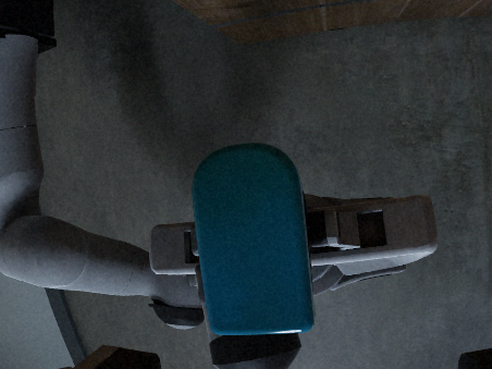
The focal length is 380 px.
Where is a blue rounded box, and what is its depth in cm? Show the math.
Location: (255, 200)
Endpoints: (242, 142), (258, 334)
Apparent span = √((258 - 242)² + (334 - 142)²) = 193 px
Physical span ≈ 9.0 cm
Depth = focal length × physical span / apparent span = 380 × 9.0 / 193 = 17.7 cm
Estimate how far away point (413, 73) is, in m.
0.891
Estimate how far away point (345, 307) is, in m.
1.005
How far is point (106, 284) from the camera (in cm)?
59.4
